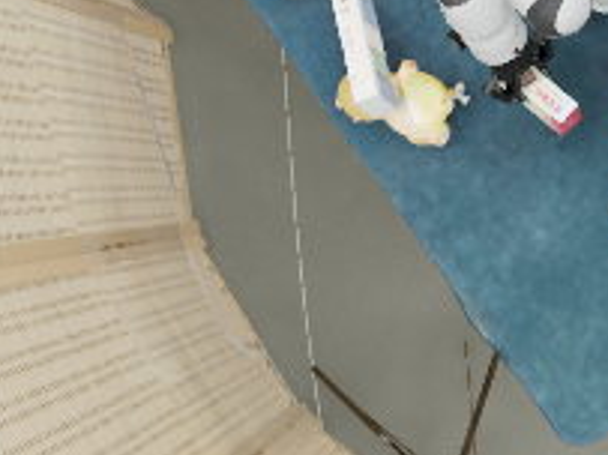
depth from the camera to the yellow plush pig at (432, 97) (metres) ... 2.3
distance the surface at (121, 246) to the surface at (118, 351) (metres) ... 0.4
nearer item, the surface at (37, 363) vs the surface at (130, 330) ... surface at (37, 363)
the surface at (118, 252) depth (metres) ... 2.7
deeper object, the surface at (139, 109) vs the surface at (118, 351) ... surface at (139, 109)
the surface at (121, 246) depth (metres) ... 2.7
